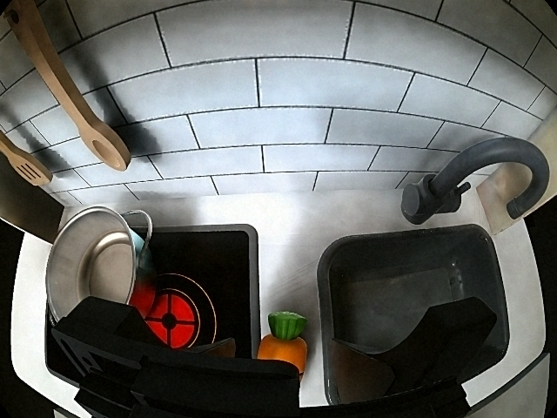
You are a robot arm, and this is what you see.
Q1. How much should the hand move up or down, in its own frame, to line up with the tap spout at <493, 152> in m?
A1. Should be 0.134 meters up.

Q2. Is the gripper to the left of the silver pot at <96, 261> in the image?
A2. Nope

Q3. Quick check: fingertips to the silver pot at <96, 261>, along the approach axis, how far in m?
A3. Roughly 0.064 meters ahead of the tips.

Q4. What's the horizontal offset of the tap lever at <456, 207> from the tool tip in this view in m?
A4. 0.185 meters to the right or so.

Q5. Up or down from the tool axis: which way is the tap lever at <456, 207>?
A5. Shift up.

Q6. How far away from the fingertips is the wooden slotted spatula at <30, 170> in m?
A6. The gap is 0.267 meters.

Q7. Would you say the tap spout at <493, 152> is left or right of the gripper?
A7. Right for the tap spout at <493, 152>.

